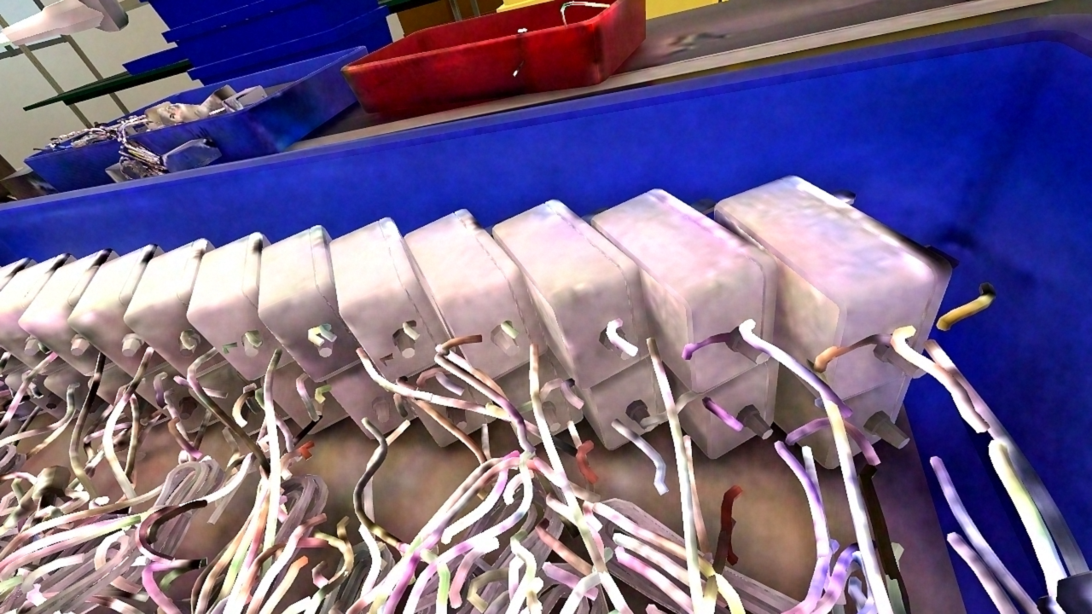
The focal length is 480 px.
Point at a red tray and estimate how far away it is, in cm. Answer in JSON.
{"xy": [510, 37], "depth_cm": 50.8}
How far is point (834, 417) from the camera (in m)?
0.105
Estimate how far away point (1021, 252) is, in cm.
12.8
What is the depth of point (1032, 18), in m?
0.127
